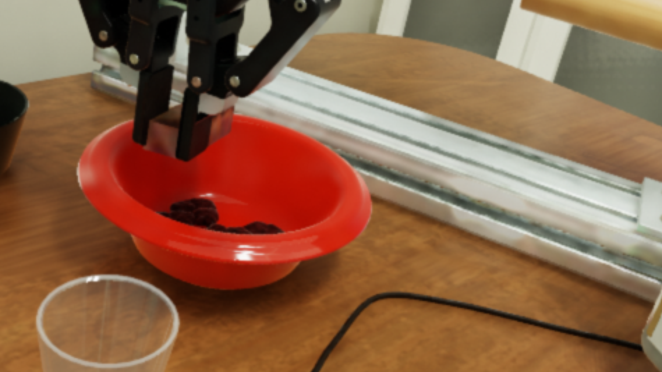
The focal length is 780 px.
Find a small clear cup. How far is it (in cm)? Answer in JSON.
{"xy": [120, 335], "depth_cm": 28.9}
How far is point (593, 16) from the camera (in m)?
0.409
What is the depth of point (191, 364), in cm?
33.6
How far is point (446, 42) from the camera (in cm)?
214.6
